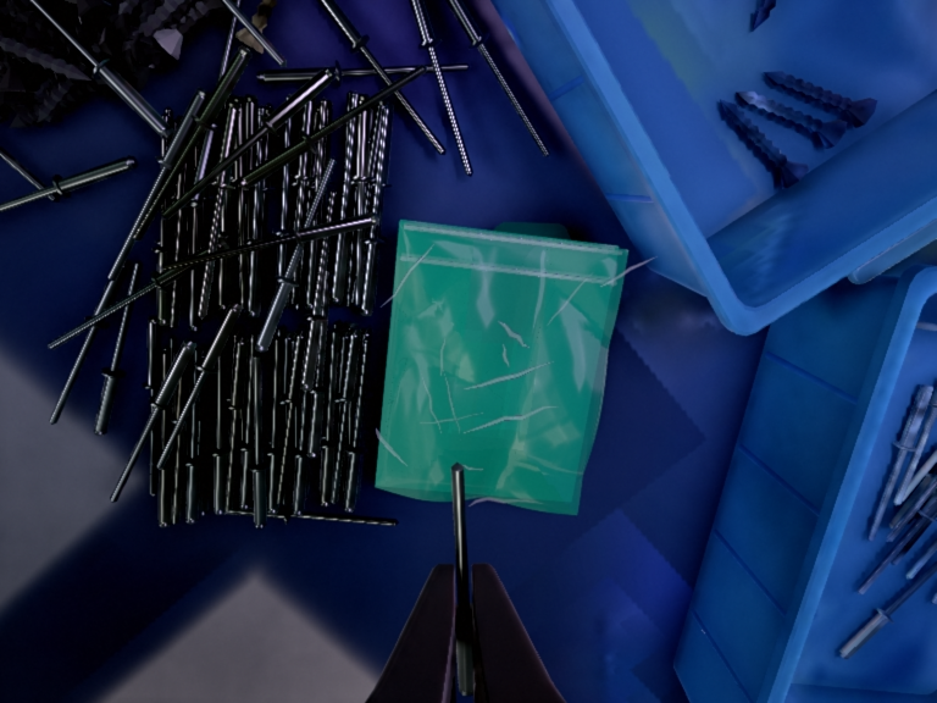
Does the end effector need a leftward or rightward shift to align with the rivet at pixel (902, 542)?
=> right
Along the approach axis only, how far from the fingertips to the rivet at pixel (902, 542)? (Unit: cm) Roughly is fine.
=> approximately 6 centimeters
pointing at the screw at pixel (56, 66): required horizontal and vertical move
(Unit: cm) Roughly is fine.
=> left by 8 centimeters; up by 8 centimeters
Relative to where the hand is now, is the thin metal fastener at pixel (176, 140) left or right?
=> left
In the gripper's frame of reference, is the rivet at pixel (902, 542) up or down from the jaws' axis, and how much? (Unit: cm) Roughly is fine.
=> down by 5 centimeters
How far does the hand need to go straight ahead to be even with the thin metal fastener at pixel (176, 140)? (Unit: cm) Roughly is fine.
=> approximately 7 centimeters
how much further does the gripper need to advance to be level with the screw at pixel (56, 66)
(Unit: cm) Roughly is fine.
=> approximately 7 centimeters
